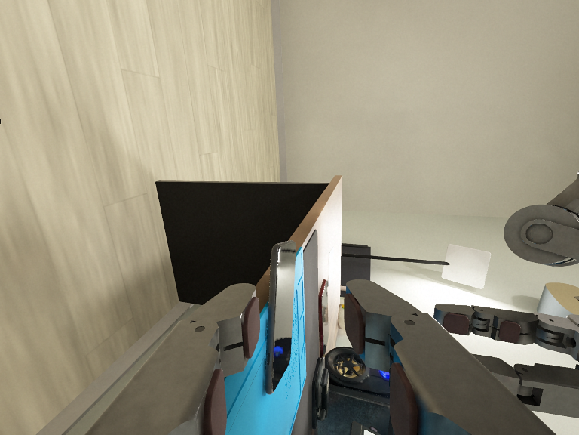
Depth of the smartphone at 323,328 from the viewer?
[A] 889 mm
[B] 1400 mm
[C] 358 mm
[D] 564 mm
=> [D]
Any idea how far the black phone stand at 320,373 is from the smartphone at 323,328?
[A] 121 mm
[B] 81 mm
=> [B]
does the camera sit more than 200 mm from the black phone stand at 320,373
[A] Yes
[B] No
=> [A]
